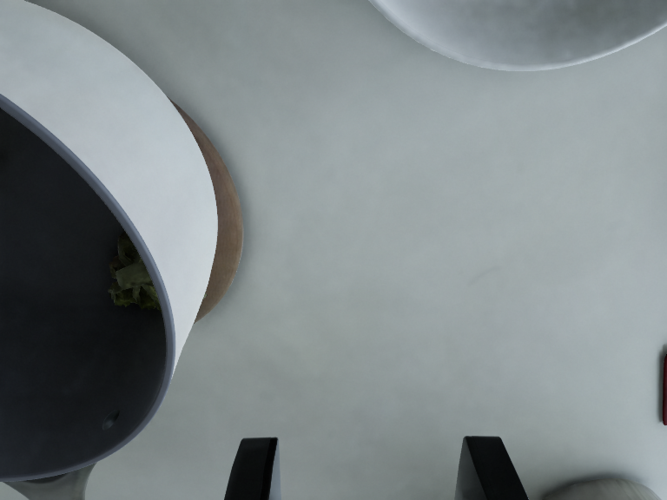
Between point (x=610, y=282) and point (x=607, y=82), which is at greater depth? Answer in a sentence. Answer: Point (x=610, y=282) is more distant.
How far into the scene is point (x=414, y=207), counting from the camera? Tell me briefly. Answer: Around 28.1 cm.
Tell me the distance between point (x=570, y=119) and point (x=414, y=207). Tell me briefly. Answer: Looks like 9.4 cm.
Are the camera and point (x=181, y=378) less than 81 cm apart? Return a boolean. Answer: True
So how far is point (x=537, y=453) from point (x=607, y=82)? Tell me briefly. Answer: Best guess: 29.9 cm.
